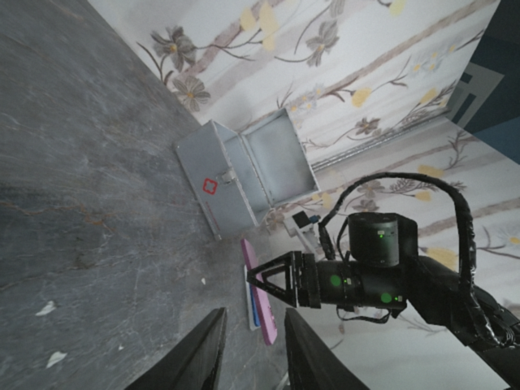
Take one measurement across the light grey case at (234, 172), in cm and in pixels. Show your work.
Real span ≈ 33.3 cm
Endpoints: (194, 192), (301, 141)
Apparent span = √((301 - 194)² + (192 - 141)²) = 119 px
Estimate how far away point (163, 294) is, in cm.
22.5
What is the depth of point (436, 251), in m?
0.540
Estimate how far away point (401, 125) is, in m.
0.751
